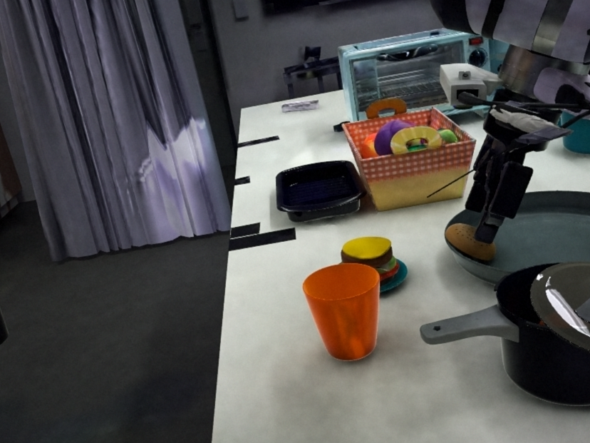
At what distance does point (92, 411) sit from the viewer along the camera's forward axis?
1917mm

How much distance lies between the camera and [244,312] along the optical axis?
2.501ft

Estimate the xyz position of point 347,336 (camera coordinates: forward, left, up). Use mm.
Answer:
(607, -52, -113)

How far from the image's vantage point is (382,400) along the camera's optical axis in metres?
0.563

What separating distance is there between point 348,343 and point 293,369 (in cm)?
6.5

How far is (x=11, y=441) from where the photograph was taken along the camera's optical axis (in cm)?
184.8

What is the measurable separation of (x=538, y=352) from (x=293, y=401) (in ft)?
0.737

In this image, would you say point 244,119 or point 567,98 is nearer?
point 567,98

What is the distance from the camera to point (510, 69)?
2.132ft

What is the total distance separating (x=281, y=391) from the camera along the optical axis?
1.973 ft

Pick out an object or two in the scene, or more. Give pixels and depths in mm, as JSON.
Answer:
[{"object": "orange cup", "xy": [348, 301], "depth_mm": 586}, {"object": "toy burger patty", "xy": [383, 258], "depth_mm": 740}, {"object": "black baking tray", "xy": [323, 197], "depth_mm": 1093}, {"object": "toy burger top bun", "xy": [454, 232], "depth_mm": 753}, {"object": "toy burger cheese slice", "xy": [364, 247], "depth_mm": 761}]

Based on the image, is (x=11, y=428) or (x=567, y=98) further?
(x=11, y=428)

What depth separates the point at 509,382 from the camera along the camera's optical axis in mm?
555

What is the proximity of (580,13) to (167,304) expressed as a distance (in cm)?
217.9

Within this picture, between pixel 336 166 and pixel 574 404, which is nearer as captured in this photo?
pixel 574 404

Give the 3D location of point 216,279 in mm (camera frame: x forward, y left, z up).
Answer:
(2626, 335, -248)

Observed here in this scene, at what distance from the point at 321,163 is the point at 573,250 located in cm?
55.4

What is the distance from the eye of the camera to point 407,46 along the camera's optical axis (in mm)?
1332
